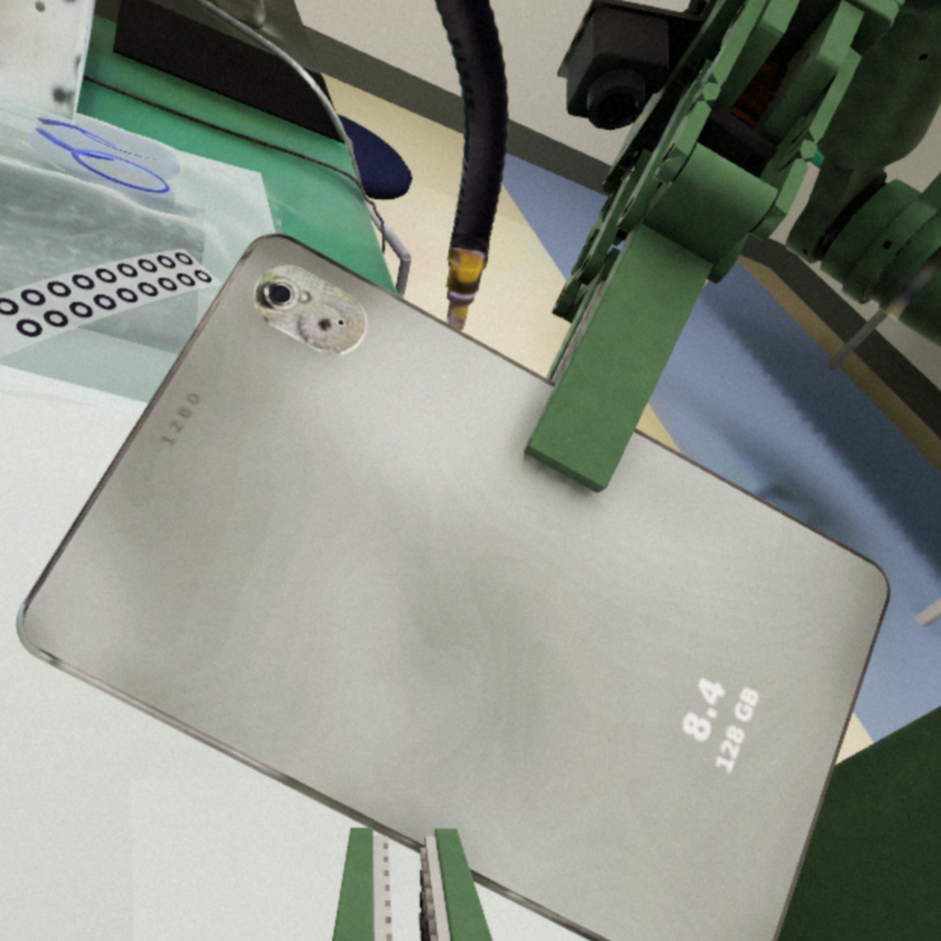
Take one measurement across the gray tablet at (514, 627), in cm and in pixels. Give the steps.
Real span ≈ 20.3 cm
Edge pixels: (131, 430), (827, 788)
Span in pixels = √((827 - 131)² + (788 - 430)²) = 783 px
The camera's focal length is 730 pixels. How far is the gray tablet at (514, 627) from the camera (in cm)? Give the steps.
Distance = focal length × real span / span in pixels = 730 × 20.3 / 783 = 18.9 cm
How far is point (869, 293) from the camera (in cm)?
52.7
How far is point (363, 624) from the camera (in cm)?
18.3
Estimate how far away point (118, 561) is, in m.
0.177
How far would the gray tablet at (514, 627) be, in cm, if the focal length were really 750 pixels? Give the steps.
Distance = focal length × real span / span in pixels = 750 × 20.3 / 783 = 19.4 cm
